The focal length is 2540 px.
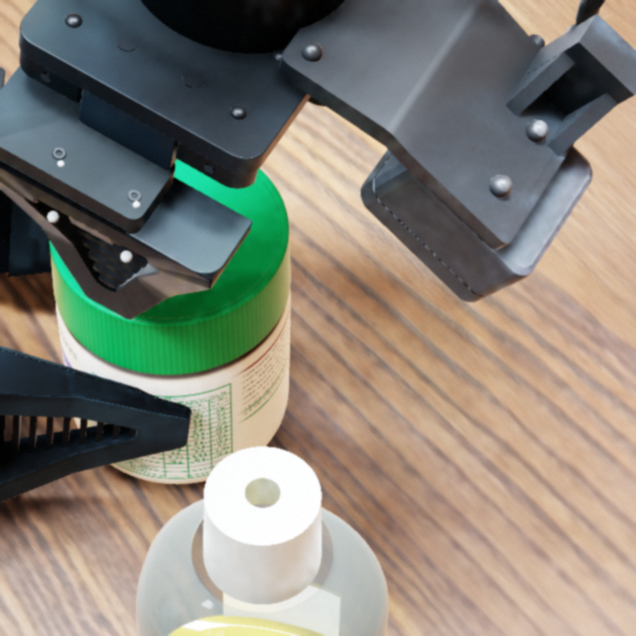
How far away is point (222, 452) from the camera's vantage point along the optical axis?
74.4cm

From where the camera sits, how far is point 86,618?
73.0 centimetres

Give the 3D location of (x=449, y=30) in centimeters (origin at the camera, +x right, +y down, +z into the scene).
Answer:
(3.1, -6.8, 60.3)

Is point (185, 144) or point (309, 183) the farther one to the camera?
point (309, 183)

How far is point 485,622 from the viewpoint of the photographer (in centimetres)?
73.2

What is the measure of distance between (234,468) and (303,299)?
23.6 centimetres

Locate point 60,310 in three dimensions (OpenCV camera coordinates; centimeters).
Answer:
(-7.3, -0.2, 71.6)

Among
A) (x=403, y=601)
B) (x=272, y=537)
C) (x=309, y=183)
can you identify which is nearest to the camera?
(x=272, y=537)

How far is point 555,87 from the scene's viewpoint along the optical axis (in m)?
0.607

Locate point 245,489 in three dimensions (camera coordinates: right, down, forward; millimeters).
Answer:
(-17, 40, 587)

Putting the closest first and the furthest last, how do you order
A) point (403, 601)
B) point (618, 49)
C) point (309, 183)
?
point (618, 49) → point (403, 601) → point (309, 183)

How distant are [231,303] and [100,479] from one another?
0.094m

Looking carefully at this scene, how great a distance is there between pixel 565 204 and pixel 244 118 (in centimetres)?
8.2

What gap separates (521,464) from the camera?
30.13 inches

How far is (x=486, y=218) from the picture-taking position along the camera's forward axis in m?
0.592

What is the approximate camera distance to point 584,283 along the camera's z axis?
2.650ft

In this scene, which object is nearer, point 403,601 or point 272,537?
point 272,537

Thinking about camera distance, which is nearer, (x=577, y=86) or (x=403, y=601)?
(x=577, y=86)

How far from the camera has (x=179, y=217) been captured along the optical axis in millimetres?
606

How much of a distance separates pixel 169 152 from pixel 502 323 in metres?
0.225

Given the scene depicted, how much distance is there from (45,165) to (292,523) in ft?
0.350

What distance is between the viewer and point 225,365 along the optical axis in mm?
711

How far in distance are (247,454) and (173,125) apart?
0.078m
